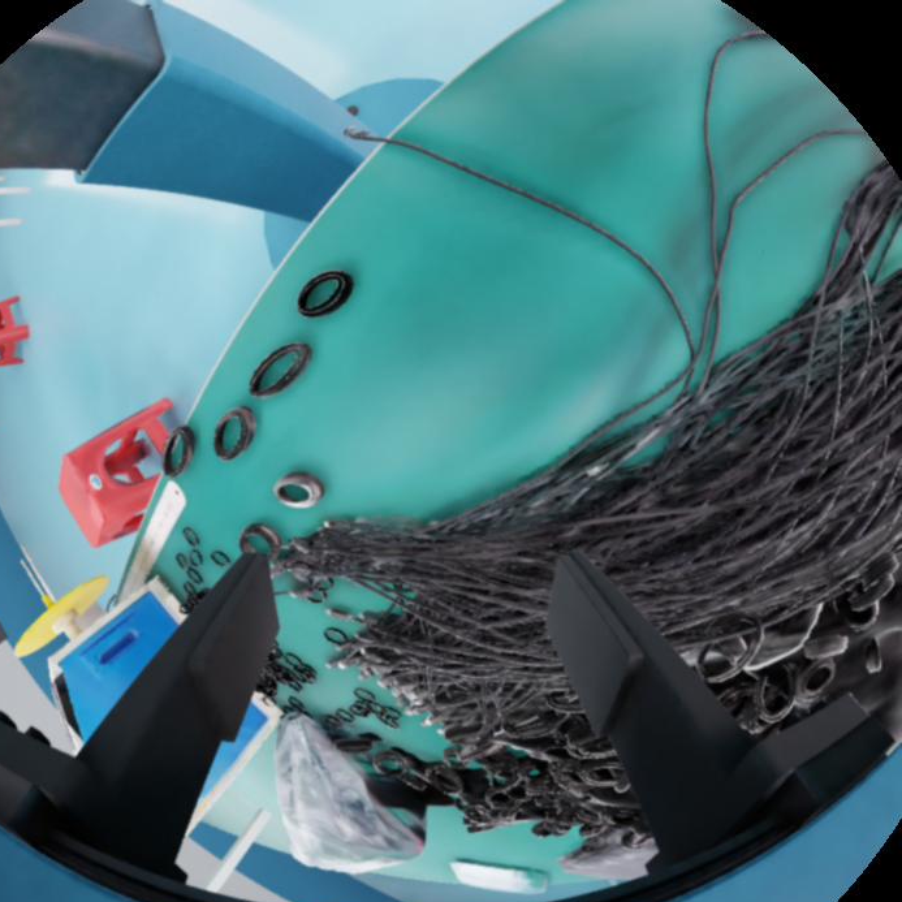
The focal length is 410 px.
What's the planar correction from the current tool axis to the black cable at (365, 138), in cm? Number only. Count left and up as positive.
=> 3.0, 23.2
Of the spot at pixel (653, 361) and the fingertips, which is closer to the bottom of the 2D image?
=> The fingertips
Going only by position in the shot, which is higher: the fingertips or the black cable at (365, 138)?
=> The black cable at (365, 138)
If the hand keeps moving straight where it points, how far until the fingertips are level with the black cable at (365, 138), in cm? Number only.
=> 19.8
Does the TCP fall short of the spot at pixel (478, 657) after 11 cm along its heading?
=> Yes
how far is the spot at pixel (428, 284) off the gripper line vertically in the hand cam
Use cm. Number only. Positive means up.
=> 11.3
